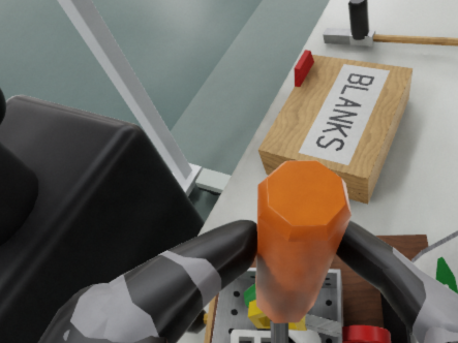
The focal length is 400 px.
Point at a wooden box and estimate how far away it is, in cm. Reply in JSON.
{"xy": [361, 131], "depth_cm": 39.5}
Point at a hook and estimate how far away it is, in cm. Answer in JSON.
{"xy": [299, 224], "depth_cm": 8.8}
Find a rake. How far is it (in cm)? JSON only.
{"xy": [357, 12], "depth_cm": 49.0}
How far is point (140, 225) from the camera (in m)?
0.603
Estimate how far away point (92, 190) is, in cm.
51.2
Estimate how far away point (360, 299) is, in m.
0.268
